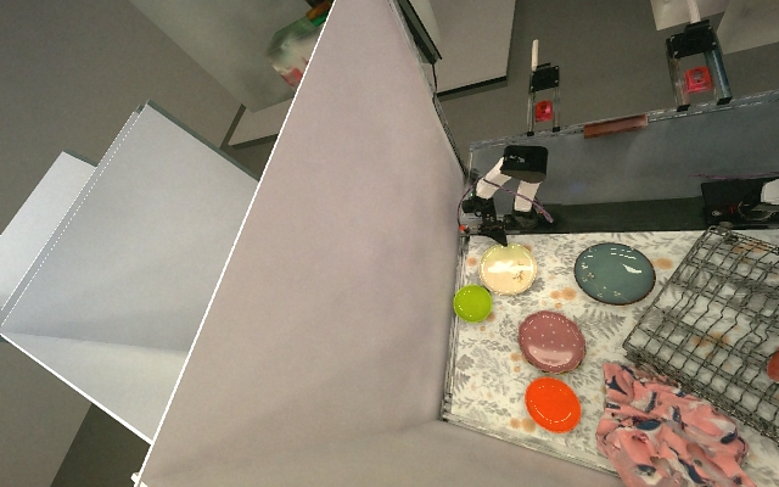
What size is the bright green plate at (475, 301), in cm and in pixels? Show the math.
Real size ≈ 14.9 cm
Opposite edges: (452, 303), (491, 303)
Size in pixels = 491 - 452 = 39 px
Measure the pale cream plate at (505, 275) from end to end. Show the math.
Real size ≈ 18.9 cm
Opposite edges: (507, 247), (507, 294)
Size in pixels = 294 - 247 = 47 px
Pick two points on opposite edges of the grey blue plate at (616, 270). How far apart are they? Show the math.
Real size ≈ 21.1 cm
Opposite edges: (614, 242), (614, 304)
Size in pixels = 304 - 242 = 62 px
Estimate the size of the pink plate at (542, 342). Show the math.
Real size ≈ 19.1 cm
Opposite edges: (532, 363), (570, 320)
Size in pixels = sqrt((570 - 532)^2 + (363 - 320)^2) = 57 px
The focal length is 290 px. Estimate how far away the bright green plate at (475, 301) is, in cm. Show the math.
Depth = focal length * real size / size in pixels = 290 * 14.9 / 39 = 110.8 cm
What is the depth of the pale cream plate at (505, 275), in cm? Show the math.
Depth = focal length * real size / size in pixels = 290 * 18.9 / 47 = 116.6 cm
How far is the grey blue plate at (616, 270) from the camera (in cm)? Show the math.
Depth = focal length * real size / size in pixels = 290 * 21.1 / 62 = 98.7 cm
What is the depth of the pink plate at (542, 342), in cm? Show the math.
Depth = focal length * real size / size in pixels = 290 * 19.1 / 57 = 97.2 cm
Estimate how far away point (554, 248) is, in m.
1.10
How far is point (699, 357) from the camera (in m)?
0.80
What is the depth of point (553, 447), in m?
0.89
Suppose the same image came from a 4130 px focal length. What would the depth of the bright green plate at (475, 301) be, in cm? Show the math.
Depth = focal length * real size / size in pixels = 4130 * 14.9 / 39 = 1577.9 cm
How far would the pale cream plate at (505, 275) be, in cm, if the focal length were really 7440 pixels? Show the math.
Depth = focal length * real size / size in pixels = 7440 * 18.9 / 47 = 2991.8 cm
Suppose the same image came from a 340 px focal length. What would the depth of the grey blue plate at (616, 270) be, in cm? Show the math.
Depth = focal length * real size / size in pixels = 340 * 21.1 / 62 = 115.7 cm
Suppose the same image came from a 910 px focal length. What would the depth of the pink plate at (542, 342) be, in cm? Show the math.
Depth = focal length * real size / size in pixels = 910 * 19.1 / 57 = 304.9 cm
